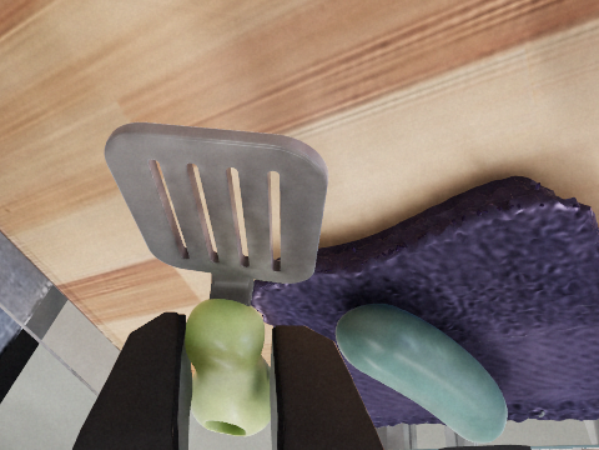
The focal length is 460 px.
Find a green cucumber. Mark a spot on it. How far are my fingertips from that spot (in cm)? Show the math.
Where the fingertips would meet: at (230, 347), depth ≈ 10.6 cm
Green cucumber: at (423, 355), depth ≈ 13.7 cm
Forward = object depth - fingertip depth = 13.7 - 10.6 = 3.1 cm
Right of the fingertips ≈ 5.6 cm
Down from the fingertips ≈ 1.0 cm
Distance = √(forward² + right² + down²) = √(3.1² + 5.6² + 1.0²) = 6.5 cm
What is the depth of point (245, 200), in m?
0.072
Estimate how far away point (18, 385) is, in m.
1.544
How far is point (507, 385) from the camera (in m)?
0.166
